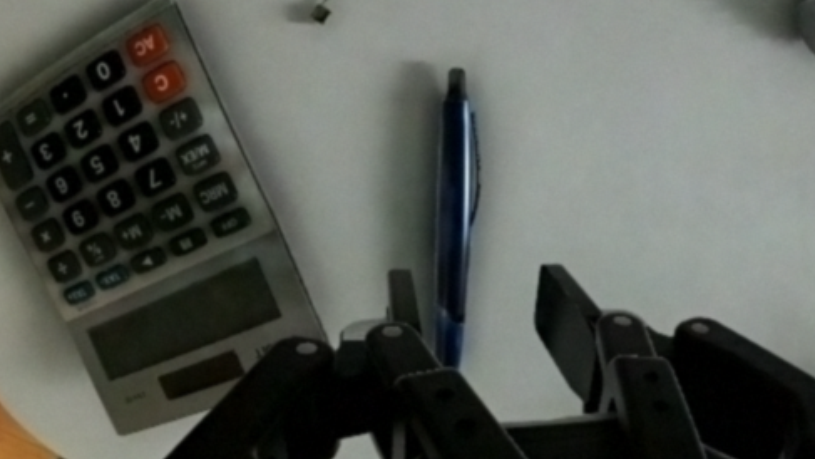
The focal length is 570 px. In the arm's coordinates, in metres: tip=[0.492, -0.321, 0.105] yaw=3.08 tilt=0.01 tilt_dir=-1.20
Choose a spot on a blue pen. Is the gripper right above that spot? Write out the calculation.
Blue pen: at (447, 334)
Spot straight below the gripper: (458, 254)
Offset right in the picture ≈ -0.003 m
Offset up in the picture ≈ -0.032 m
Picture right, in the arm's axes = (cos(yaw), sin(yaw)) = (cos(3.08), sin(3.08)) = (-0.998, 0.062)
Picture up, in the arm's axes = (-sin(yaw), cos(yaw)) = (-0.062, -0.998)
Move = offset right × picture right + offset up × picture up = -0.003 × (-0.998, 0.062) + (-0.032) × (-0.062, -0.998) = (0.005, 0.032) m
Target = tip + move = (0.492, -0.321) + (0.005, 0.032) = (0.497, -0.289) m
Distance to move = √(0.005² + 0.032²) = 0.032 m
Lined up (within 0.02 m)? 0.032 ≥ 0.02, so no
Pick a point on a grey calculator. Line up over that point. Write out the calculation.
Grey calculator: at (154, 283)
Spot straight below the gripper: (458, 254)
Offset right in the picture ≈ -0.112 m
Offset up in the picture ≈ -0.008 m
Picture right, in the arm's axes = (cos(yaw), sin(yaw)) = (cos(3.08), sin(3.08)) = (-0.998, 0.062)
Picture up, in the arm's axes = (-sin(yaw), cos(yaw)) = (-0.062, -0.998)
Move = offset right × picture right + offset up × picture up = -0.112 × (-0.998, 0.062) + (-0.008) × (-0.062, -0.998) = (0.112, 0.001) m
Target = tip + move = (0.492, -0.321) + (0.112, 0.001) = (0.604, -0.320) m
Distance to move = √(0.112² + 0.001²) = 0.112 m
Lined up already (within 0.02 m)? 0.112 ≥ 0.02, so no
